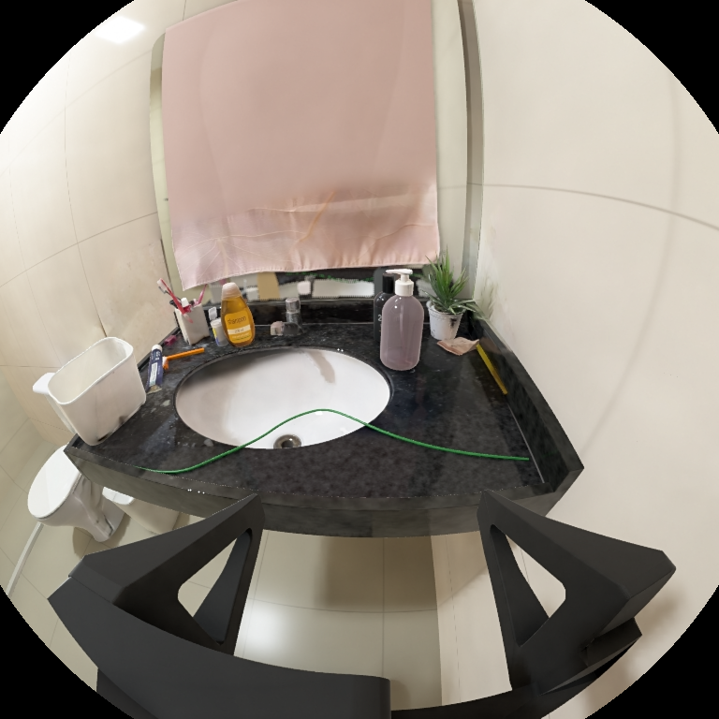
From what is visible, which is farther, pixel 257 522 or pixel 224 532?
pixel 257 522

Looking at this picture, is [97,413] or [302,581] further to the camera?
[302,581]

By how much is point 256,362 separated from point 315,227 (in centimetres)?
32.4

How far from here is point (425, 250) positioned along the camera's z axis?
0.583 meters

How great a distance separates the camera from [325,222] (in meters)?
0.570

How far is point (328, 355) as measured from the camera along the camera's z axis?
0.608 metres

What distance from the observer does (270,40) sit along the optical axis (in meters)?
0.325

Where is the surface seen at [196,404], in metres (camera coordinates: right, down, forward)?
(-0.344, 0.095, 0.545)

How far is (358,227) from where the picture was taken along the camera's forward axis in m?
0.575

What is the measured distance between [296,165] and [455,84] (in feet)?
1.268

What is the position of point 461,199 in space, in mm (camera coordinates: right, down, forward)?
(218, -342, 537)

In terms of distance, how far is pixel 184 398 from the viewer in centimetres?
51.6

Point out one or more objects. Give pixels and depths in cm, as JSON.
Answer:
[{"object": "amber shampoo bottle", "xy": [243, 329], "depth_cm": 58.8}, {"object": "white toilet lid", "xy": [61, 488], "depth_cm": 67.3}, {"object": "pink cloth", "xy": [304, 102], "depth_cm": 42.2}, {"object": "pump soap bottle", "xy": [392, 350], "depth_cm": 49.9}, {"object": "white plastic bucket", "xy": [95, 375], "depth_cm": 40.0}, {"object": "potted green plant", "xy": [447, 325], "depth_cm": 58.0}]

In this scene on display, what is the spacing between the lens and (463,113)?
429 millimetres

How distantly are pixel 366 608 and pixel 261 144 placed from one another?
1.409 metres

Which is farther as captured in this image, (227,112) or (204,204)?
(204,204)

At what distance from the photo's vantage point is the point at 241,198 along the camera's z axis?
539mm

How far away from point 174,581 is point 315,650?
1.129 m
